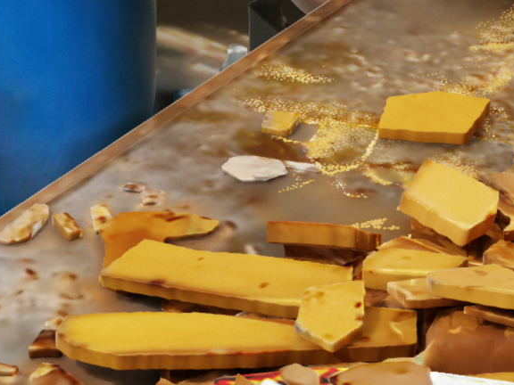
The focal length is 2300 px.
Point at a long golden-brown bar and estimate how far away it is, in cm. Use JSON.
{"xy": [170, 348], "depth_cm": 109.9}
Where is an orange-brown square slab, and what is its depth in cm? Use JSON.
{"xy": [286, 228], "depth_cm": 117.4}
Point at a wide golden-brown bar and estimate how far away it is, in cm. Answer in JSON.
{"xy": [256, 276], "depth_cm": 115.1}
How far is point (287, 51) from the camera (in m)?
1.383
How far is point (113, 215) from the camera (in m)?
1.246
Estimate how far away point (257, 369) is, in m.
1.100
